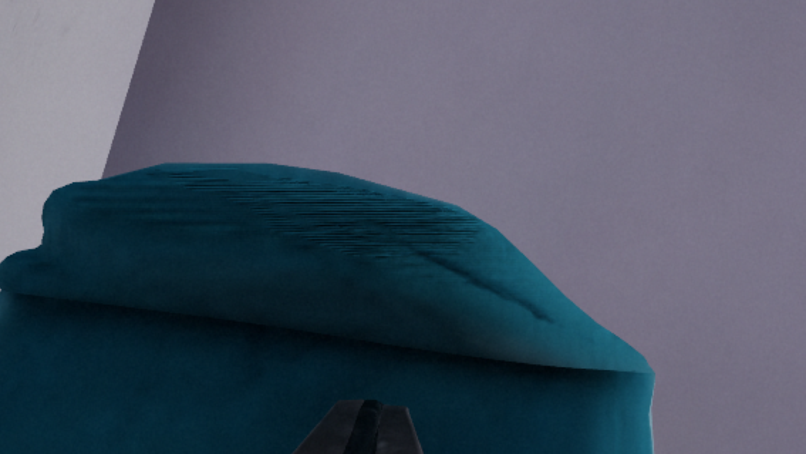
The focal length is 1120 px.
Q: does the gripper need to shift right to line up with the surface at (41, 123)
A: no
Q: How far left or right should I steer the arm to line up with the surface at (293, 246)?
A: left: 0.9 cm
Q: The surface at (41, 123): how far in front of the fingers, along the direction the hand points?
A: 24.2 cm
